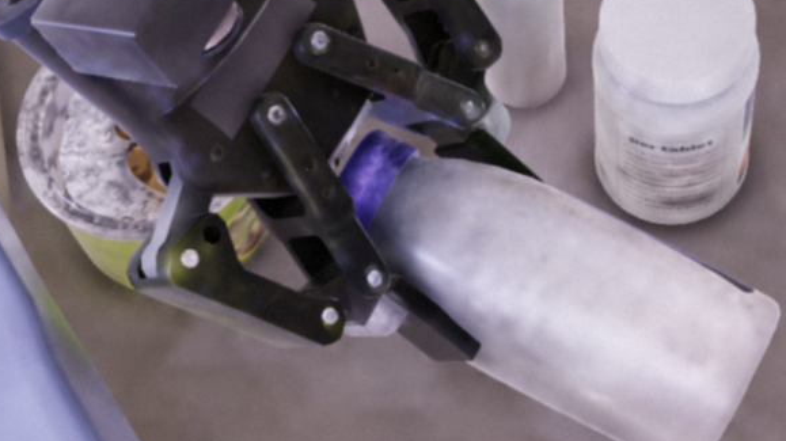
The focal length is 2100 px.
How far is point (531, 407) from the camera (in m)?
0.697
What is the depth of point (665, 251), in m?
0.609
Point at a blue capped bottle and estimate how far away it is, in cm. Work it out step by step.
Location: (515, 282)
Edges: (377, 210), (744, 393)
Apparent size = sqrt((744 - 377)^2 + (393 - 210)^2) = 410 px
True size: about 11.8 cm
Distance = focal length * true size / apparent size = 2100 * 11.8 / 410 = 60.4 cm
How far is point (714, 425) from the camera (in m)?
0.597
